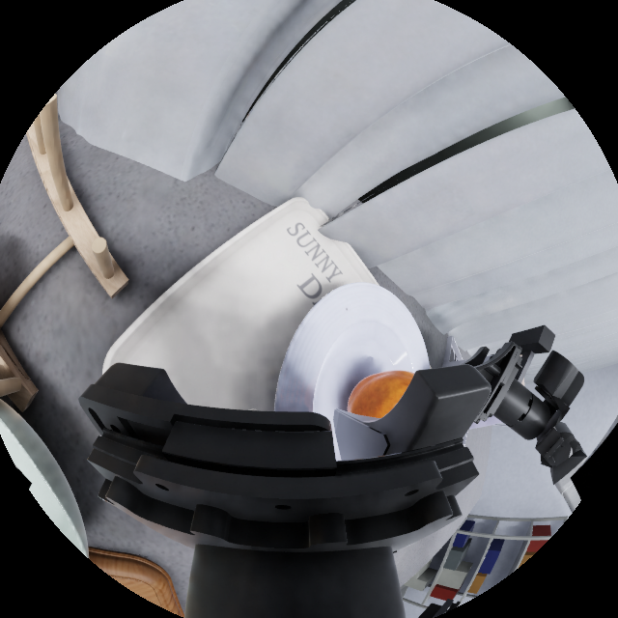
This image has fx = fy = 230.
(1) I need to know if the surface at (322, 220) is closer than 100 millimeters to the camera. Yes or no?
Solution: No
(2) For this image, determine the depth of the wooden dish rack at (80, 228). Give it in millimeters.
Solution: 86 millimeters
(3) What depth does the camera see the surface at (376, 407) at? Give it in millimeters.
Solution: 161 millimeters
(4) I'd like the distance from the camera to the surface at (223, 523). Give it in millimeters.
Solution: 24 millimeters
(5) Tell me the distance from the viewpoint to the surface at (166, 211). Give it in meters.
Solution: 0.151 meters
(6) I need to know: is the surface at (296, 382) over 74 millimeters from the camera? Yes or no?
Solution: Yes
